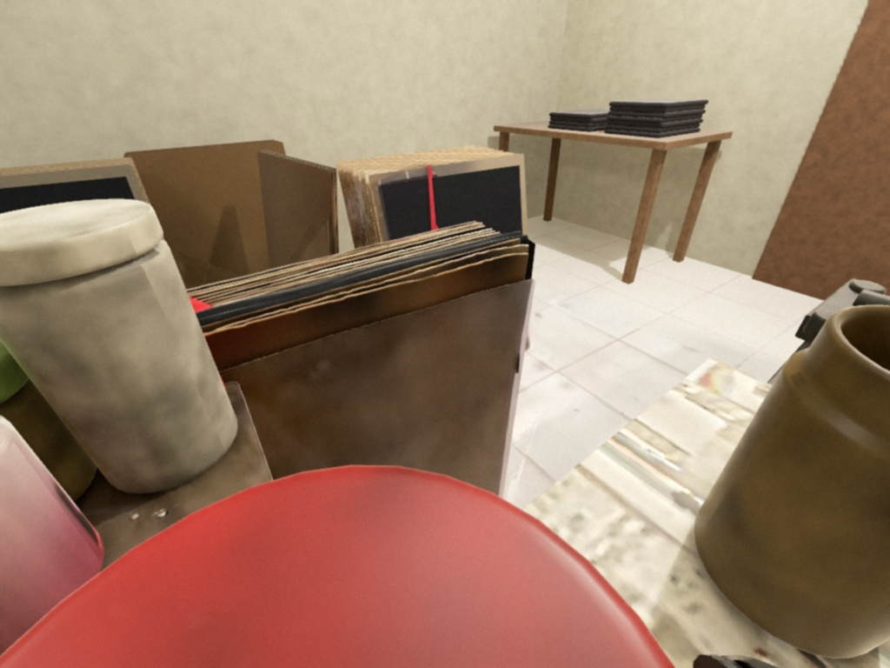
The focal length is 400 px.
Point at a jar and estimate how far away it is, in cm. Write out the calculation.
Position in the image: (122, 354)
Edge pixels: (49, 204), (162, 490)
Size in pixels = sqrt((162 - 49)**2 + (490 - 204)**2) = 308 px
Real size ~ 21.1 cm
Depth = focal length * real size / size in pixels = 400 * 21.1 / 308 = 27.4 cm
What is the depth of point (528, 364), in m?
1.68
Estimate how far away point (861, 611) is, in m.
0.16
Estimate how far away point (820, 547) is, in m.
0.16
